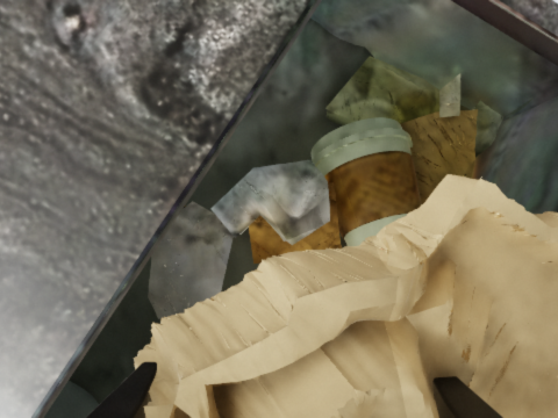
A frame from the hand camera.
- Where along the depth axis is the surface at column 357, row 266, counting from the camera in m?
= 0.095
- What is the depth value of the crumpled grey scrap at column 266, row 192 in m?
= 0.350
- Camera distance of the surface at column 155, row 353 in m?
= 0.109
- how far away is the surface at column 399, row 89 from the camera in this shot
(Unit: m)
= 0.435
